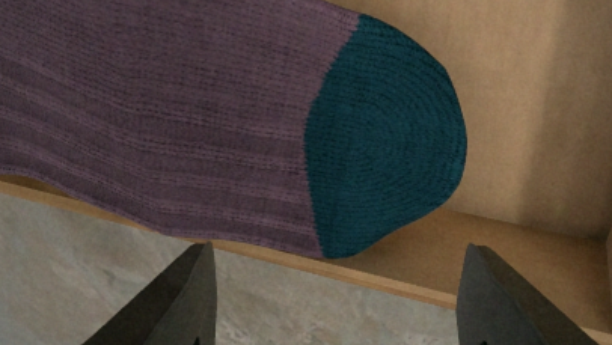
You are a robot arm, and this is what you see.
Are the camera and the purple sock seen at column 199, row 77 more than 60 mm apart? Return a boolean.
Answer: true
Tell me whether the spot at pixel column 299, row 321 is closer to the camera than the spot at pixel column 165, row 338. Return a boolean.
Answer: false
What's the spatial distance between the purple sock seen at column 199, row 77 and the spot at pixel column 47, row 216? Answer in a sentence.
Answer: It comes to 170 mm.
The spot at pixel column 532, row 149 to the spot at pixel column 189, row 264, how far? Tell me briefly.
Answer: roughly 125 mm
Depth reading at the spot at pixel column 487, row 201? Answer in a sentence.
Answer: I'd say 191 mm.
